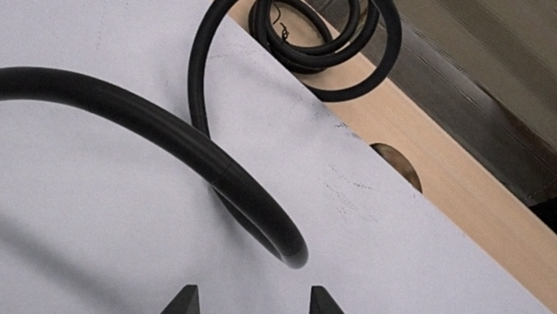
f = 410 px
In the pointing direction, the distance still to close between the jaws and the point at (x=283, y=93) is 14.5 centimetres.
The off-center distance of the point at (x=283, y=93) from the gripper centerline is 1.3 centimetres to the right.
